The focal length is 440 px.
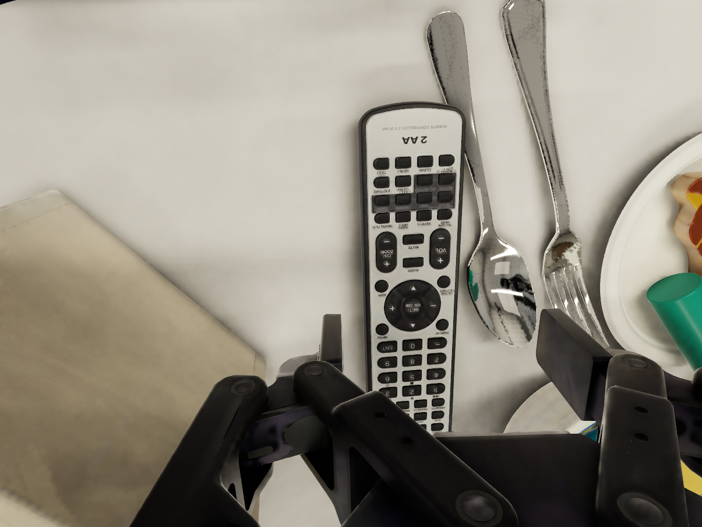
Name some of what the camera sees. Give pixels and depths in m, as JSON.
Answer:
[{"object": "black silver remote", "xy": [401, 287], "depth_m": 0.227}]

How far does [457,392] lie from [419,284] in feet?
0.314

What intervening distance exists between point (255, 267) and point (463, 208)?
11.8 centimetres

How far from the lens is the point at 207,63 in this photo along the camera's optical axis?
0.200 meters

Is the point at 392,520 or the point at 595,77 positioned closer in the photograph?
the point at 392,520

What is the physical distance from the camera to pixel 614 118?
0.240 m

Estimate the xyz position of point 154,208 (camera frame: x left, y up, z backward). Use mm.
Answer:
(98, 27, -217)

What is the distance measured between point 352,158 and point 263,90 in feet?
0.175

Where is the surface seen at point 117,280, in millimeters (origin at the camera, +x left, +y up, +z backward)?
(103, -7, -192)

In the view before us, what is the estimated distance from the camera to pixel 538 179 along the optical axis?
244 mm

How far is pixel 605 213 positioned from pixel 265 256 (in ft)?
0.646

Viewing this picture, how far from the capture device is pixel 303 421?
11.4cm

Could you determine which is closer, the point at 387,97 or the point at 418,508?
the point at 418,508

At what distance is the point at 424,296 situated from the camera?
0.758ft

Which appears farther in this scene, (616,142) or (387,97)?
(616,142)

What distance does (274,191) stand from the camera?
0.734 ft

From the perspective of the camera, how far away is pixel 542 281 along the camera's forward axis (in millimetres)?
265

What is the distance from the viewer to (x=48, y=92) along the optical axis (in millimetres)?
194
